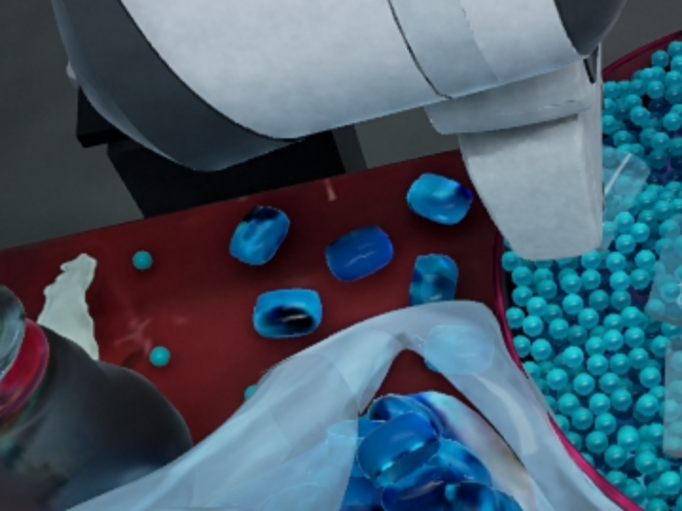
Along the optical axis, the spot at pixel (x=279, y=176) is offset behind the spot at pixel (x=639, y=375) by 23 cm.
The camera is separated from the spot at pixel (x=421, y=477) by 50 cm.
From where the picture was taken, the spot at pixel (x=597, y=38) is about 33 cm away.
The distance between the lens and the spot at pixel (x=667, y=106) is 63 cm.
